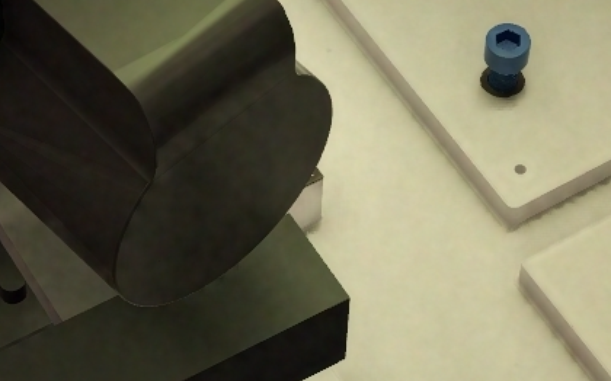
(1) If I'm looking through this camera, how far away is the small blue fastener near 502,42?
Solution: I'd estimate 76.2 centimeters.
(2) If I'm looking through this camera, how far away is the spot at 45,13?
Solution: I'd estimate 48.6 centimeters.
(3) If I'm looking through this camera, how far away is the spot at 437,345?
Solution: I'd estimate 73.0 centimeters.
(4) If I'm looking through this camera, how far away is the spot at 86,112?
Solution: I'd estimate 49.6 centimeters.
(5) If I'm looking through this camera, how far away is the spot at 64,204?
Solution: I'd estimate 50.4 centimeters.
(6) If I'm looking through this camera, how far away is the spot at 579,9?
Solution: I'd estimate 78.8 centimeters.
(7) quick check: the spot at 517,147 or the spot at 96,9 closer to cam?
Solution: The spot at 96,9 is in front.
